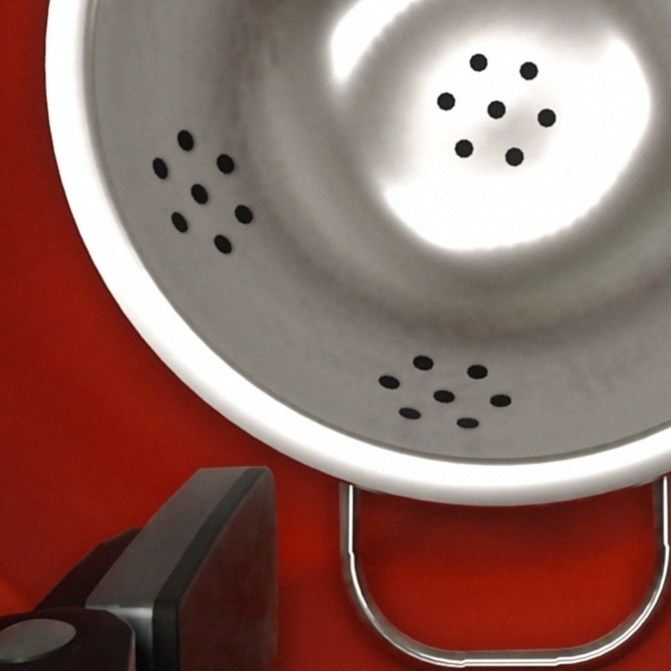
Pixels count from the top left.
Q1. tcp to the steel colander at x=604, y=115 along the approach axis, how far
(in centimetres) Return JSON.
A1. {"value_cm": 5.4}

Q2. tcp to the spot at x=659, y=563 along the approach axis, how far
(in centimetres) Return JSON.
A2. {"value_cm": 1.3}

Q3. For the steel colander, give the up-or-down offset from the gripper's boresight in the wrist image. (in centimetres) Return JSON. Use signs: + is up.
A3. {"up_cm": 4.3}

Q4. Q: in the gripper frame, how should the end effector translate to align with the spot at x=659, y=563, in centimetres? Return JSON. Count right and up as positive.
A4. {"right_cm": 1.8, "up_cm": -0.6}

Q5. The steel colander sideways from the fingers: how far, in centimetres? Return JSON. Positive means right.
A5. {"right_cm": 1.4}

